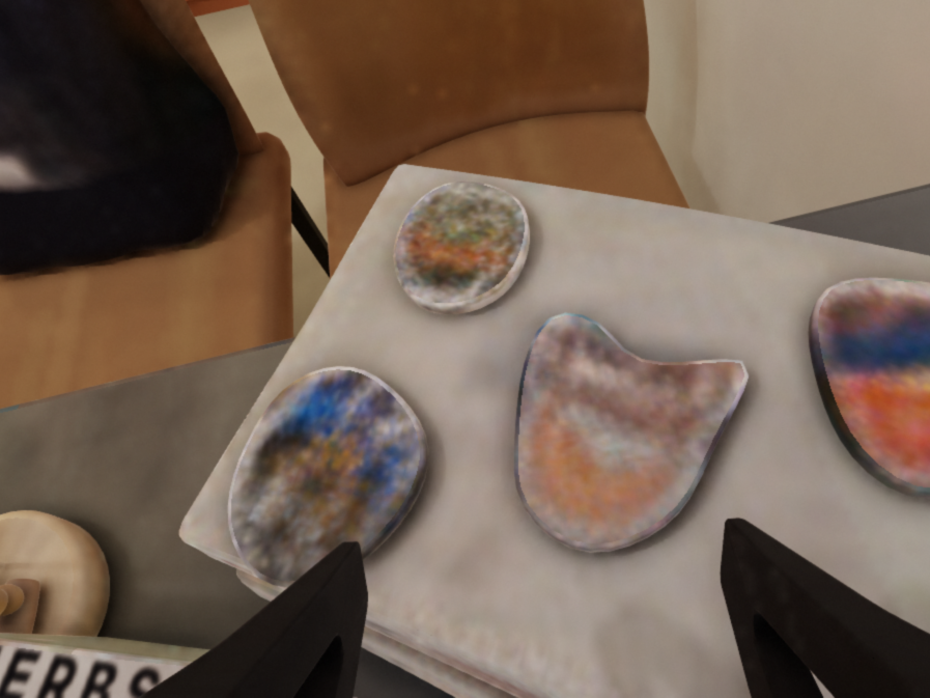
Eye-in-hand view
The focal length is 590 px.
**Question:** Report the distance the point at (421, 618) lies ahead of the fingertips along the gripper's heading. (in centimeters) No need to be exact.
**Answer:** 3

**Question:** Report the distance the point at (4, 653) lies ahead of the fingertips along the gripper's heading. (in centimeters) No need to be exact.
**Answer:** 4

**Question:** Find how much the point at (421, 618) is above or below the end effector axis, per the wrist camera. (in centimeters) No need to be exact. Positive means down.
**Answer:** 5

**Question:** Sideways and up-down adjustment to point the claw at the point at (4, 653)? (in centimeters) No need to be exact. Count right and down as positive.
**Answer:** -15, 7

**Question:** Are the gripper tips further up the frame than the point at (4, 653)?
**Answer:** yes

